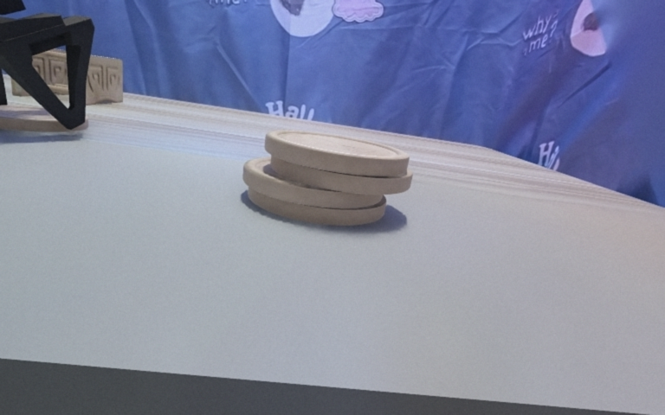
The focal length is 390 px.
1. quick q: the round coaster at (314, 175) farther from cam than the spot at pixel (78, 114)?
no
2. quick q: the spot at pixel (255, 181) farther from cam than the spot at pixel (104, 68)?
no
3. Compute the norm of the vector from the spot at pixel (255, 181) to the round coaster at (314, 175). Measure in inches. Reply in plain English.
About 1.3 inches apart.
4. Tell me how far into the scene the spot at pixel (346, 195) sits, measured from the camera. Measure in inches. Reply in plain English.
It's roughly 7.3 inches from the lens.
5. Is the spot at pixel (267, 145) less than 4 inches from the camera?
no
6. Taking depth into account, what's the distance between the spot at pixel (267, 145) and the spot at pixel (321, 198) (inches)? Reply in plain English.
~1.7 inches
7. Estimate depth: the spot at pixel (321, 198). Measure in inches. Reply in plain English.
That's 7.2 inches.
